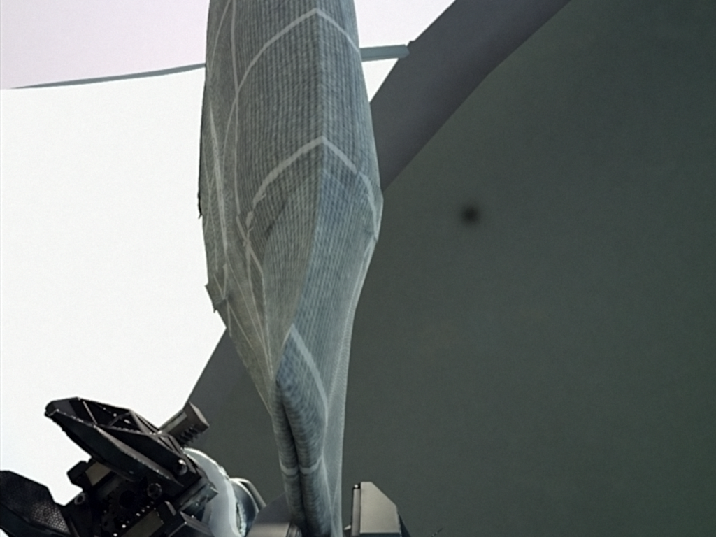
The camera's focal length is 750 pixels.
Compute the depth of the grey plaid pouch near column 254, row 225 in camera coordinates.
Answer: About 128 millimeters.
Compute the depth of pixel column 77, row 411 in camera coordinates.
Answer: About 276 millimeters.
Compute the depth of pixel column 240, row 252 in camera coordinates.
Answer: About 140 millimeters.
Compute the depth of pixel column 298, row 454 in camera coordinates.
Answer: About 106 millimeters.
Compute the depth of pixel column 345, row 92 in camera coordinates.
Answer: About 135 millimeters.
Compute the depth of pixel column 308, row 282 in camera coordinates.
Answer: About 100 millimeters.
